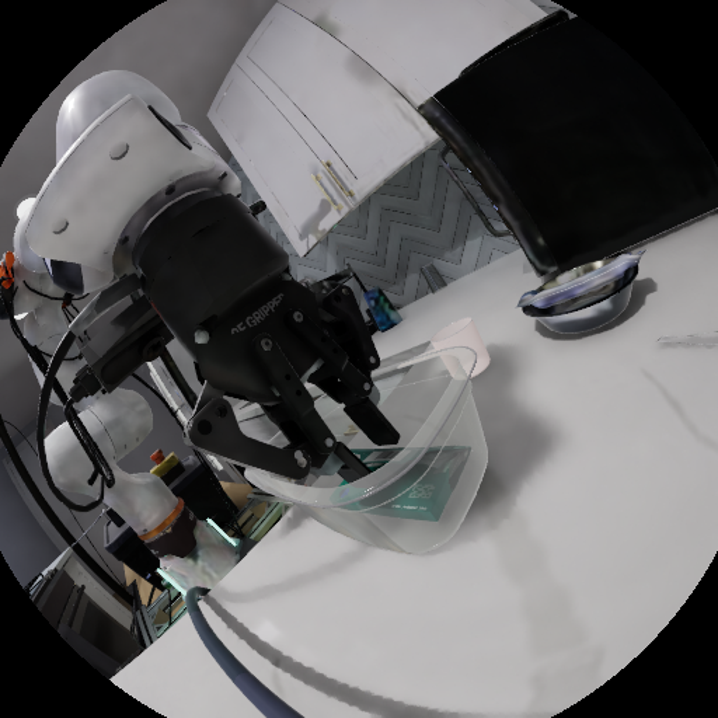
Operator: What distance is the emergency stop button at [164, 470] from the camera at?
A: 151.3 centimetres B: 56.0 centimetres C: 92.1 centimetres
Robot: B: 56.0 centimetres
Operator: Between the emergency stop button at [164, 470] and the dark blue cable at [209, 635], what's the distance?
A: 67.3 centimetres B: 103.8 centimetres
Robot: A: 67.3 centimetres
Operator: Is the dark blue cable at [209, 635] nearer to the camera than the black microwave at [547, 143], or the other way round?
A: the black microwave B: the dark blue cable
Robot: B: the dark blue cable
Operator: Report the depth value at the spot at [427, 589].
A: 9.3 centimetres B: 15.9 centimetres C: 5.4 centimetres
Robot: A: 9.3 centimetres
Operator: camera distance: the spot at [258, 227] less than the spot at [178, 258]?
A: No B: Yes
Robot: A: No
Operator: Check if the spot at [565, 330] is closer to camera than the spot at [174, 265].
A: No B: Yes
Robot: A: No
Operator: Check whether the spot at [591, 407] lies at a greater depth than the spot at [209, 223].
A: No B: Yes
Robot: B: Yes
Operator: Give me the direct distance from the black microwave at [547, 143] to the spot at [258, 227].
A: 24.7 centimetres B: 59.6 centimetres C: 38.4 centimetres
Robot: C: 38.4 centimetres
